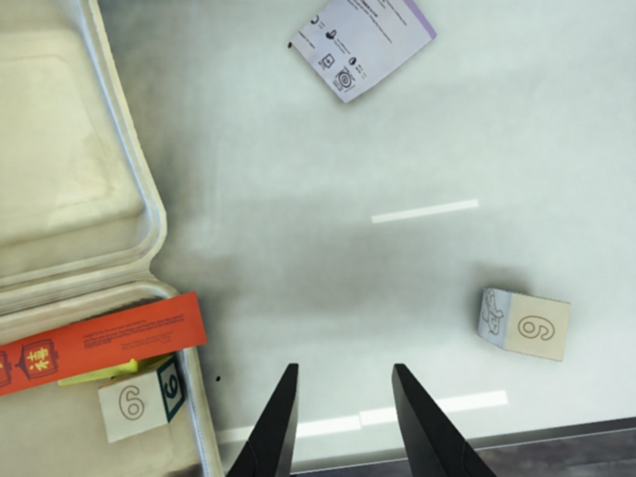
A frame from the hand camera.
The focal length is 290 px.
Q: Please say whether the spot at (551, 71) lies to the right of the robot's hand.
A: yep
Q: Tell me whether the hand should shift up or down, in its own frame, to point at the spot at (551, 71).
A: up
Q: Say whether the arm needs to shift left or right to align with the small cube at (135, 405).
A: left
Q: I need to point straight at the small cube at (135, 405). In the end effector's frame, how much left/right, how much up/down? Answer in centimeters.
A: 10.9 cm left, 4.6 cm down
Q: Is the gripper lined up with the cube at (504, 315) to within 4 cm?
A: nope
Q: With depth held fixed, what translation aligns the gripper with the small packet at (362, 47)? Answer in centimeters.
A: 1.7 cm right, 12.6 cm up
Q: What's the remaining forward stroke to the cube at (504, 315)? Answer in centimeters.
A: 3.6 cm
